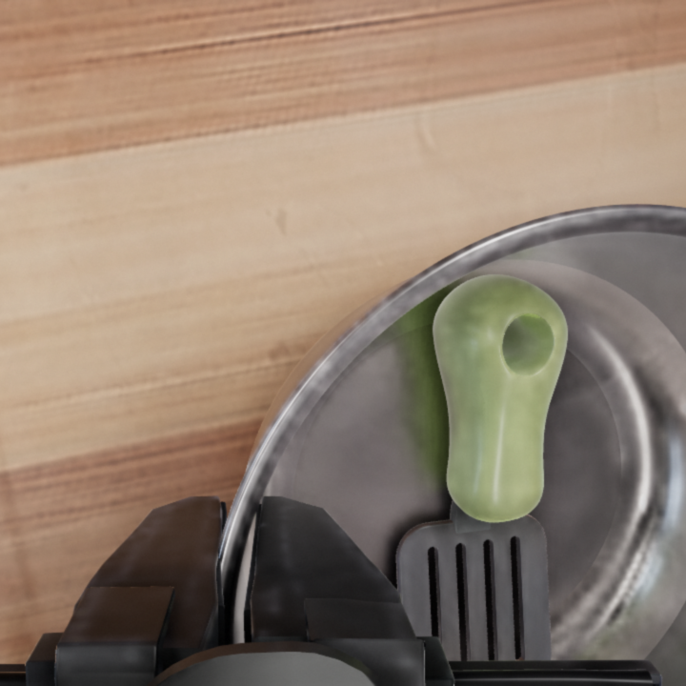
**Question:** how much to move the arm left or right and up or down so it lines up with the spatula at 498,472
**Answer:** Right: 1.8 inches, up: 0.5 inches.

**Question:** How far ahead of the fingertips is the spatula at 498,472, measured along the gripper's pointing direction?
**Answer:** Approx. 0.6 inches.

